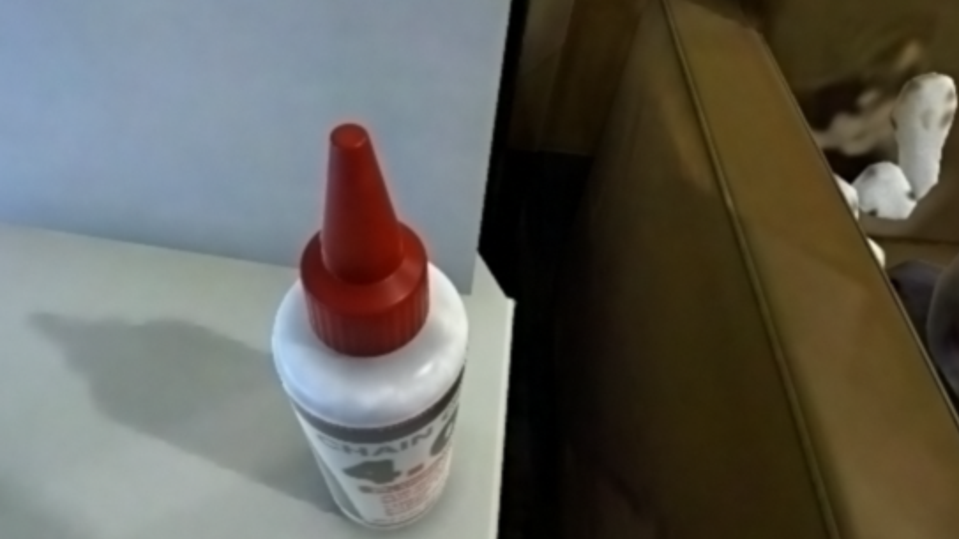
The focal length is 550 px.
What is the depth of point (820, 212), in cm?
41.5
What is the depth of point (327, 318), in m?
0.095
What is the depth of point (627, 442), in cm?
58.2
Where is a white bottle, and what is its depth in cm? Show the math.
Location: (387, 416)
Endpoints: (294, 411), (460, 388)
Span in pixels = √((460 - 294)² + (411 - 388)²) = 168 px
Actual span ≈ 3.5 cm
Distance = focal length × actual span / span in pixels = 550 × 3.5 / 168 = 11.5 cm
